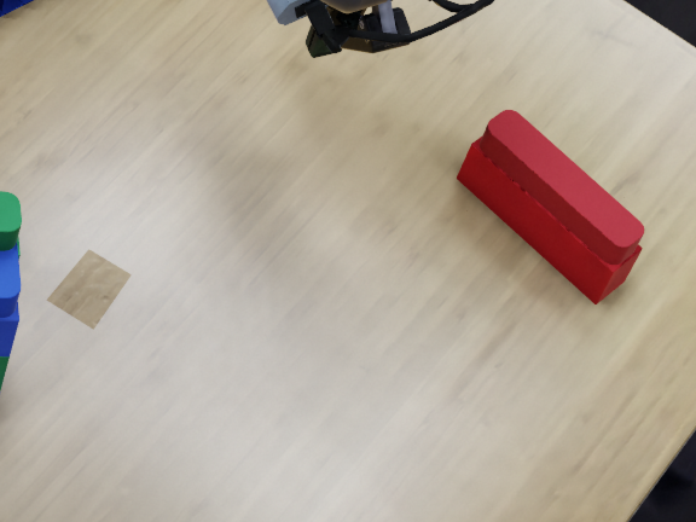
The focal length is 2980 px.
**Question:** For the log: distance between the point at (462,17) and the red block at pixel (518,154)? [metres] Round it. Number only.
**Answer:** 0.2

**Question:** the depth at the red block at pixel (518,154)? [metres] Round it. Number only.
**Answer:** 1.9

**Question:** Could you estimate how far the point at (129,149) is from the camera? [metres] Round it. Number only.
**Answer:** 1.9

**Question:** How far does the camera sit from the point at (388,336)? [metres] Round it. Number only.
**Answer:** 1.9

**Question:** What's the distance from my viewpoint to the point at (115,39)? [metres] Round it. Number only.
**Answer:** 2.0

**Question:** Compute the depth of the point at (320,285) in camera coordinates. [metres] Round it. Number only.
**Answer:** 1.9

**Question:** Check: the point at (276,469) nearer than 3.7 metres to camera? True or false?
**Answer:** true

